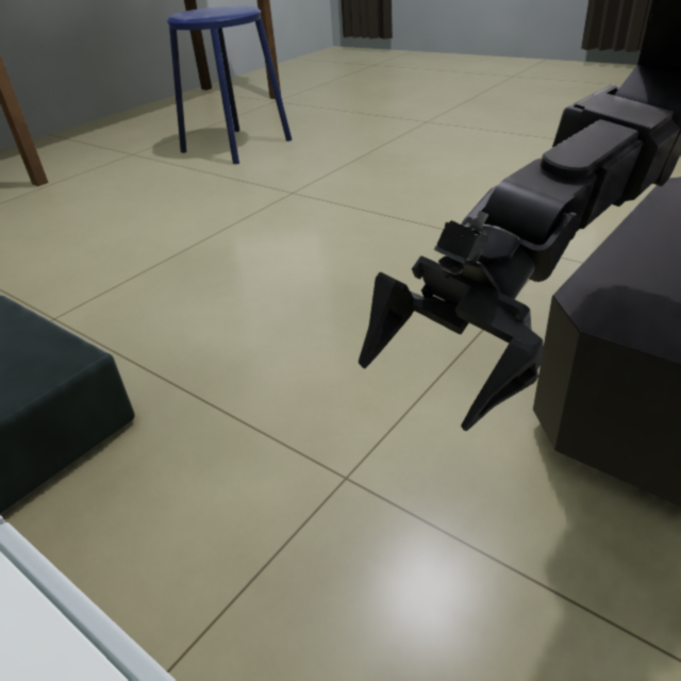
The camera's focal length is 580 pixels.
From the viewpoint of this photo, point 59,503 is 86.0 centimeters away.
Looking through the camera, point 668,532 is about 75.2 centimeters away.
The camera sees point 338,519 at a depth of 80.3 centimeters.
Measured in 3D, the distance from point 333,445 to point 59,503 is 41.6 centimeters.
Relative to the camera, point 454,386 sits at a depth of 100.9 centimeters.
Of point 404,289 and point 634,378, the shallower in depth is point 404,289.
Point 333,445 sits 91.7 centimeters from the camera.
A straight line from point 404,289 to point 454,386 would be 54.0 centimeters long.
